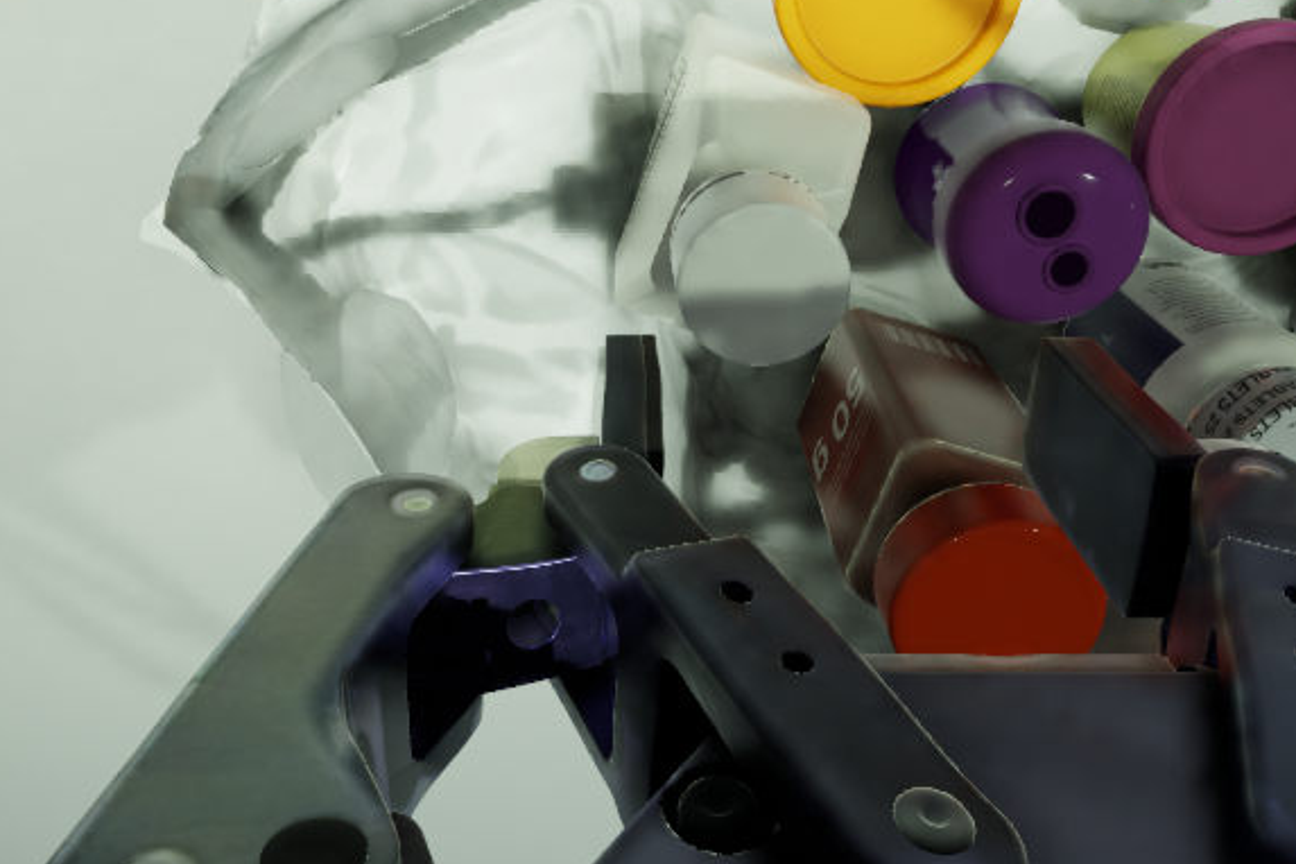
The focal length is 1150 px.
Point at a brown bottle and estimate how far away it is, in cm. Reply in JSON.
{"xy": [948, 421], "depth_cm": 25.6}
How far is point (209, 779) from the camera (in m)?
0.08
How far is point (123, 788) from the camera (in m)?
0.08
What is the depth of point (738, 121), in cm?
21.5
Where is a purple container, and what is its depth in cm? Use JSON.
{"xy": [1016, 256], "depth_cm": 24.8}
